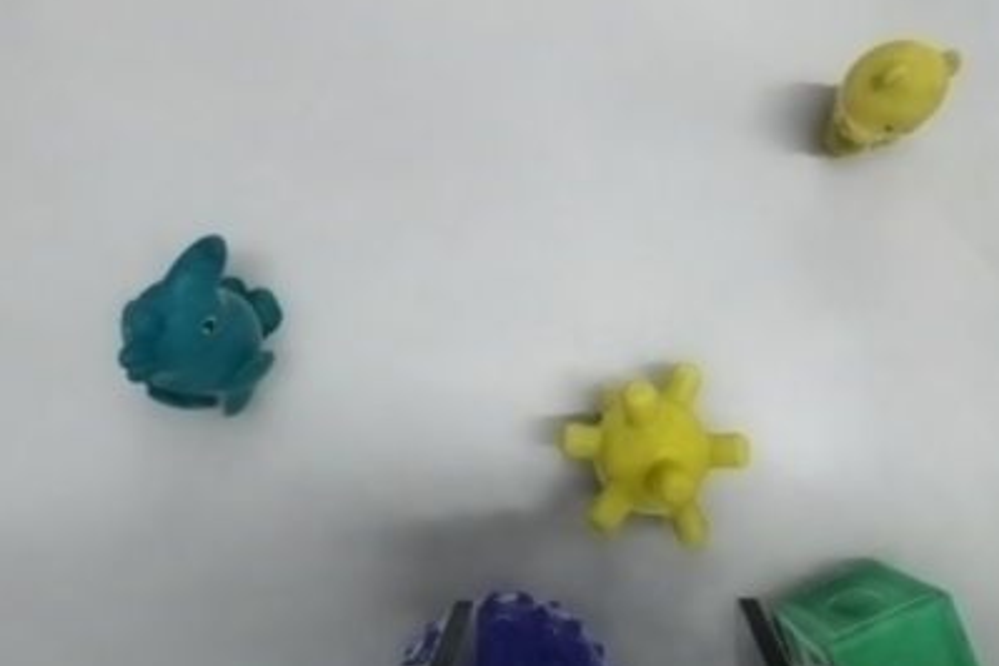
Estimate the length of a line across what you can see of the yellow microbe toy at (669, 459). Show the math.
True size ~ 5.8 cm
Opposite edges: (603, 485), (740, 433)
Size in pixels = sqrt((740 - 603)**2 + (485 - 433)**2) = 147 px
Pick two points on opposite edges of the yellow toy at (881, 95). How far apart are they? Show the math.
True size ~ 3.9 cm
Opposite edges: (844, 76), (926, 120)
Size in pixels = sqrt((926 - 844)**2 + (120 - 76)**2) = 93 px
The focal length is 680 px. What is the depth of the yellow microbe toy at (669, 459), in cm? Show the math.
Depth = focal length * true size / size in pixels = 680 * 5.8 / 147 = 26.8 cm
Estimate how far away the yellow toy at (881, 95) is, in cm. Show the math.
Depth = focal length * true size / size in pixels = 680 * 3.9 / 93 = 28.5 cm
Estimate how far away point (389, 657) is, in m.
0.281
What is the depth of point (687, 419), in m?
0.268
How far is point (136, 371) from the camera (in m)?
0.236
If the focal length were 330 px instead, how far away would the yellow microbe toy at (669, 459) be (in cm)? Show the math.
Depth = focal length * true size / size in pixels = 330 * 5.8 / 147 = 13.0 cm
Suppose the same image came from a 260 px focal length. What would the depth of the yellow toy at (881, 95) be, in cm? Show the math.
Depth = focal length * true size / size in pixels = 260 * 3.9 / 93 = 10.9 cm
